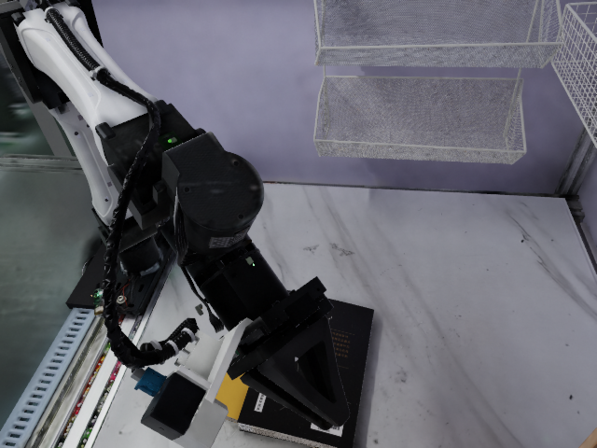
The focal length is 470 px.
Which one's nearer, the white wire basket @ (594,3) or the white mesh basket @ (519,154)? The white wire basket
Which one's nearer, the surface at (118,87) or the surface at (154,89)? The surface at (118,87)
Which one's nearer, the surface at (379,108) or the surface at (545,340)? The surface at (545,340)
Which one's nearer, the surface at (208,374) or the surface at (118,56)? The surface at (208,374)
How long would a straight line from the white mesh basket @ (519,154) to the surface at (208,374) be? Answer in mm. 609mm
